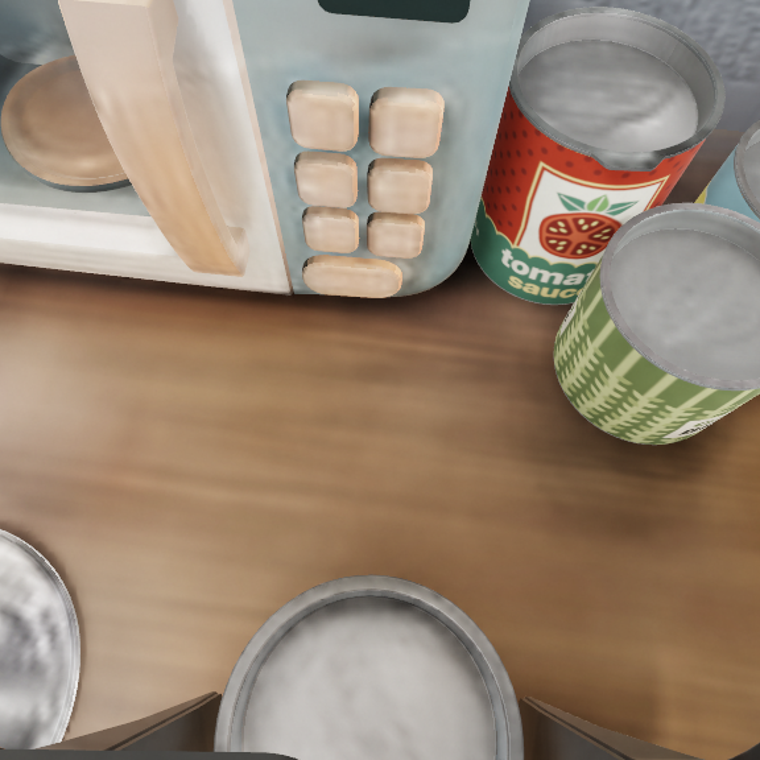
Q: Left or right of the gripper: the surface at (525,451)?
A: right
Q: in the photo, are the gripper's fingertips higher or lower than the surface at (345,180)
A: lower
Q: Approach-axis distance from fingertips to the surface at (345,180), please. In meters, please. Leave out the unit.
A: 0.064
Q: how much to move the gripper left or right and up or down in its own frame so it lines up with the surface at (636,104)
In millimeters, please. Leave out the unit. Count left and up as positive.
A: -80, 143
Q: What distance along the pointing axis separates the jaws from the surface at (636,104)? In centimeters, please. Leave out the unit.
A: 9.1
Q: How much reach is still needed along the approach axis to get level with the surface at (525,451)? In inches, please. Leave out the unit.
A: 2.9
